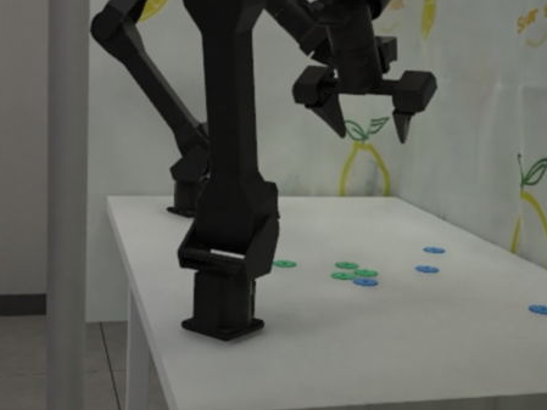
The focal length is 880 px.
### distance camera the spot at column 240, row 357
Report lengths in inches. Format: JSON
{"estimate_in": 33.5}

### Would the spot at column 325, row 91 be farther from the viewpoint than the spot at column 205, row 145? Format: JSON
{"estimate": false}

### Give me the depth of the spot at column 81, row 391. Report lengths in inches. Format: JSON
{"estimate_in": 23.1}

### How far into the scene is the spot at column 254, row 293, counting from the camera? Report lengths in inches. Format: JSON
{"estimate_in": 36.8}

